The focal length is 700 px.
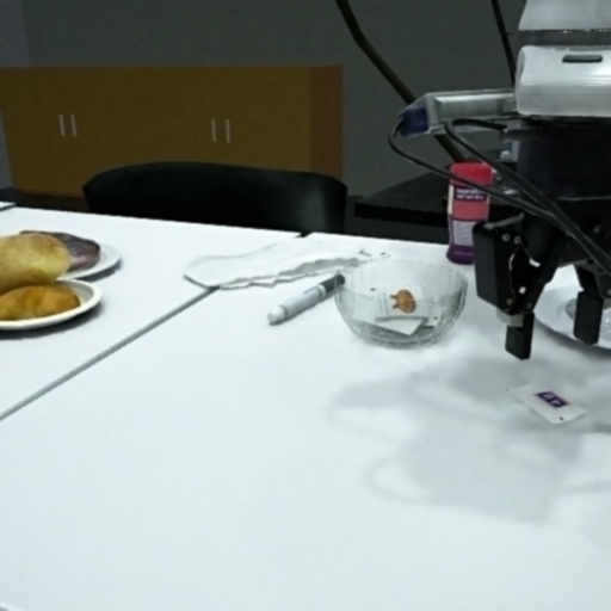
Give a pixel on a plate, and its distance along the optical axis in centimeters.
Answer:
[90, 290], 76.5 centimeters

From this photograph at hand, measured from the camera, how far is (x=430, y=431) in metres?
0.501

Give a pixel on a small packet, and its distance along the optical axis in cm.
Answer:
(542,395), 54.5 cm

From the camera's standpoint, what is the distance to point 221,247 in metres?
0.972

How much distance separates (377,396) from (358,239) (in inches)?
19.13

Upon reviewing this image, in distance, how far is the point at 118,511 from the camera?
1.370ft

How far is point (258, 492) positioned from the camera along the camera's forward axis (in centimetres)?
43.4

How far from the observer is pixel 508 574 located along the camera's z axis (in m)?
0.364

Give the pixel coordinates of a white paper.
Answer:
(252, 265)

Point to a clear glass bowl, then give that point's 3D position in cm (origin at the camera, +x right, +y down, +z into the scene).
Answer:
(351, 300), at (4.1, -0.5, 62.1)

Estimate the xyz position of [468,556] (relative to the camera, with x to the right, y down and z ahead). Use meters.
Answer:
(0.088, 0.135, 0.377)

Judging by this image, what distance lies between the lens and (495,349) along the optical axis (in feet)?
2.087

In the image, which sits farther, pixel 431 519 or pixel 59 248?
pixel 59 248

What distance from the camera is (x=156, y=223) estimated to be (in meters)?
1.110

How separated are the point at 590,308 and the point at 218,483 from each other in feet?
0.995

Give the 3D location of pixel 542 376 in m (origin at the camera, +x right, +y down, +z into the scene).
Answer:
(0.197, 0.059, 0.582)

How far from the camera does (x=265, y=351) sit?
0.636 metres

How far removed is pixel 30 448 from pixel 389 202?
840mm

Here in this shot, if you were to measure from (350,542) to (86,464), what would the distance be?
0.618 feet

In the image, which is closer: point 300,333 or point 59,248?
point 300,333

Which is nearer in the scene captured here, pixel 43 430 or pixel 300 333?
pixel 43 430
